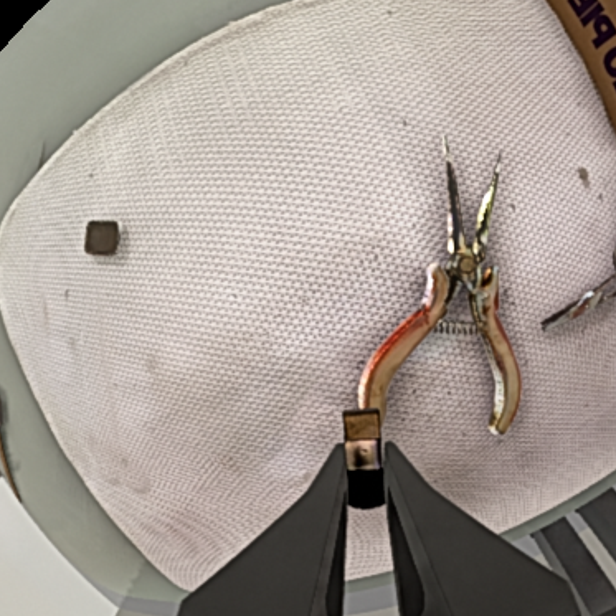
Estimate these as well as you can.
gripper pushed 7 cm where it points... still short of the needle-nose pliers at (466, 261)?
(A) Yes
(B) No
B
Lateral offset direction of the needle-nose pliers at (466, 261) relative to the TCP: left or right?
(A) right
(B) left
A
gripper has to go right for the small silver scissors at (595, 299)?
(A) Yes
(B) No
A
